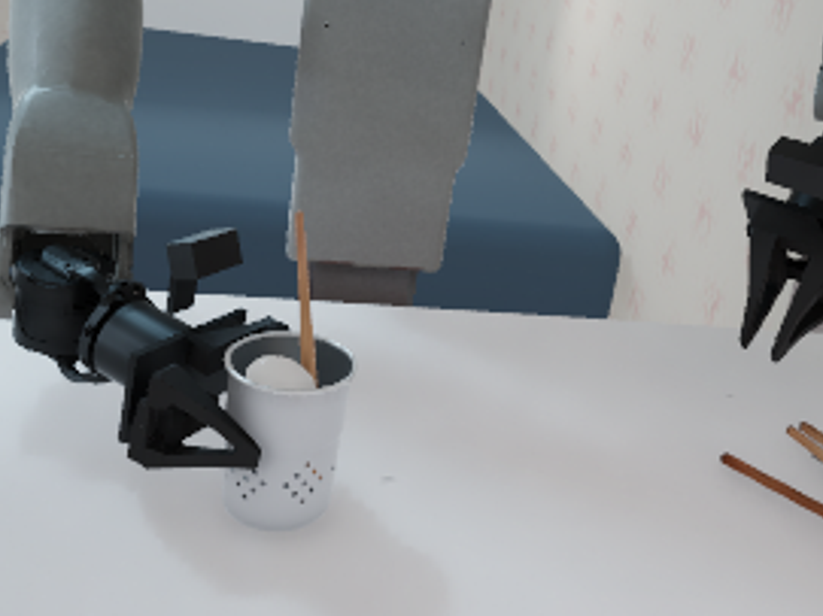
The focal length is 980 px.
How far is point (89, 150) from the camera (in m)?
0.734
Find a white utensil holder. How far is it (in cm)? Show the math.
Pixel: (311, 426)
Edge pixels: (287, 530), (292, 330)
Size in pixels = sqrt((292 - 287)^2 + (530 - 330)^2) = 200 px
Physical size ≈ 12.7 cm
Depth = focal length * physical size / size in pixels = 980 * 12.7 / 200 = 62.2 cm
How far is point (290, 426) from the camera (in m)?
0.592
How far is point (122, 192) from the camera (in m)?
0.732
